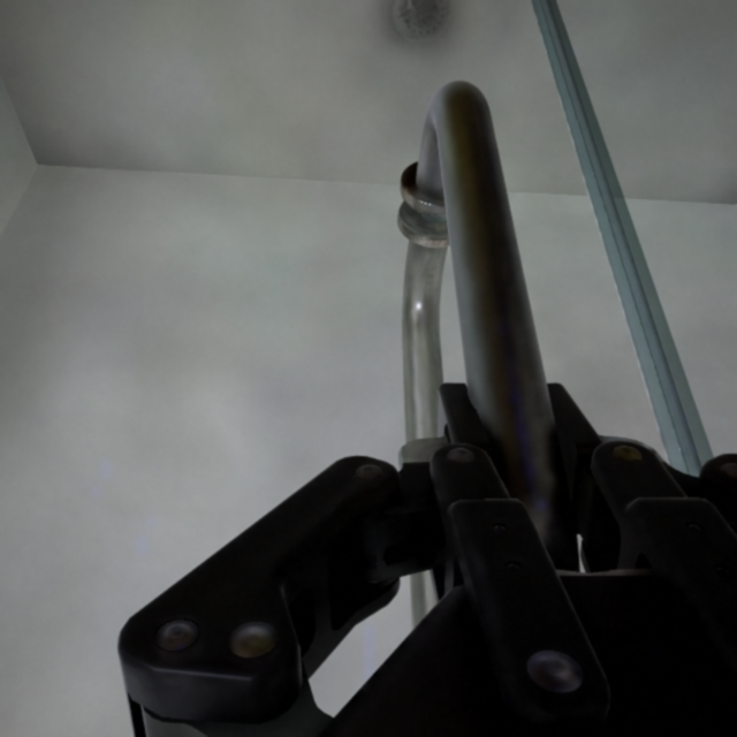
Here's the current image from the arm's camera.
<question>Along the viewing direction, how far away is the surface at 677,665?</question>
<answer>80 mm</answer>
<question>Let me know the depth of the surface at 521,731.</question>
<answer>69 mm</answer>
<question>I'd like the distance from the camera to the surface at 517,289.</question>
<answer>167 mm</answer>
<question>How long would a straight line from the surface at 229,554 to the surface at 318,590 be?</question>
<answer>17 mm</answer>
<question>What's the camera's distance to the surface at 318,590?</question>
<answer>105 mm</answer>
